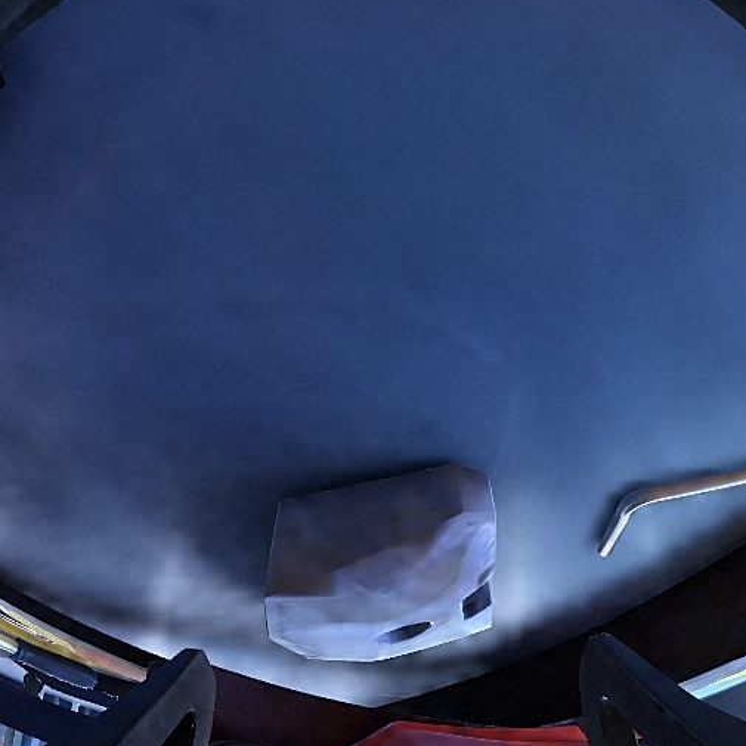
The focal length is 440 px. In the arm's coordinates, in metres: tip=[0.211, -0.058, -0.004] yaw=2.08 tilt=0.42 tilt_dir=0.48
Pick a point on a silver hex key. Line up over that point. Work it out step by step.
Silver hex key: pixel (718, 482)
Going straight down, the gripper lands at: (397, 625)
Offset right in the picture ≈ 0.086 m
Offset up in the picture ≈ 0.027 m
Picture right, in the arm's axes = (cos(yaw), sin(yaw)) = (cos(2.08), sin(2.08)) = (-0.487, 0.873)
Picture up, in the arm's axes = (-sin(yaw), cos(yaw)) = (-0.873, -0.487)
Move = offset right * picture right + offset up * picture up = 0.086 * (-0.487, 0.873) + 0.027 * (-0.873, -0.487) = (-0.065, 0.062) m
Goal = tip + move = (0.211, -0.058) + (-0.065, 0.062) = (0.146, 0.004) m
Distance to move = sqrt((-0.065)^2 + 0.062^2) = 0.090 m
Lined up before the move (within 0.02 m)? 0.090 >= 0.02, so no
